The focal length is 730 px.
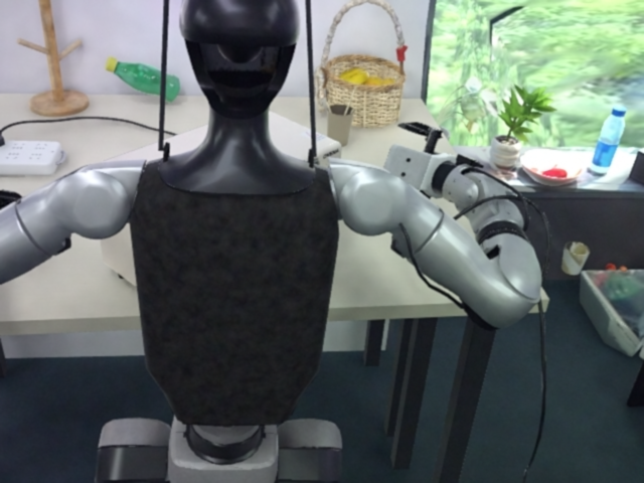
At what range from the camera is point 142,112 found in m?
1.529

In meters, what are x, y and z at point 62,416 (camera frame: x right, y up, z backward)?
(-0.653, -0.440, -1.832)

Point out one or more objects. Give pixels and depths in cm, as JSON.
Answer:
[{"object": "white power strip", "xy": [47, 157], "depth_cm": 128.5}, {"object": "blue water bottle", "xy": [605, 163], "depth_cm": 233.8}, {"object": "storage bin", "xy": [611, 303], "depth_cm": 216.1}, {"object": "wooden mug tree stand", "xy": [72, 100], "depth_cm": 153.0}, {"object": "wicker basket", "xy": [367, 108], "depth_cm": 147.7}, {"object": "potted plant", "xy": [507, 144], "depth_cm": 228.7}]

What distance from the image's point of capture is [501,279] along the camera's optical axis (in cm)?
77.3

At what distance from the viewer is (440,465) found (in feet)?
4.610

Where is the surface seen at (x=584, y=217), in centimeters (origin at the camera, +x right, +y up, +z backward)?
(83.4, 7.5, -231.2)

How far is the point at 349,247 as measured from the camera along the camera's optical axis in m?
1.152

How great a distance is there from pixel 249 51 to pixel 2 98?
108.4 cm

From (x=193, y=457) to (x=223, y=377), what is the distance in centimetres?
15.0

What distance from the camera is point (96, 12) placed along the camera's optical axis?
1.499m

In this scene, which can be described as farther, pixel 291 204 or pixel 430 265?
pixel 430 265

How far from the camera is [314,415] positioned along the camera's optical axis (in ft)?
6.175

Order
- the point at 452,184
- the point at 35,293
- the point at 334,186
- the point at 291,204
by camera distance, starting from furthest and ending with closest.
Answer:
the point at 35,293 > the point at 452,184 > the point at 334,186 > the point at 291,204

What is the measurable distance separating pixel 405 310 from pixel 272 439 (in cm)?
27.3

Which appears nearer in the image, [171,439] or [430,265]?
[430,265]

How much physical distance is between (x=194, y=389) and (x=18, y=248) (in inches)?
9.13

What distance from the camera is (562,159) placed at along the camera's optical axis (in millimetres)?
2345

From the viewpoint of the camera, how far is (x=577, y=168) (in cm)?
229.6
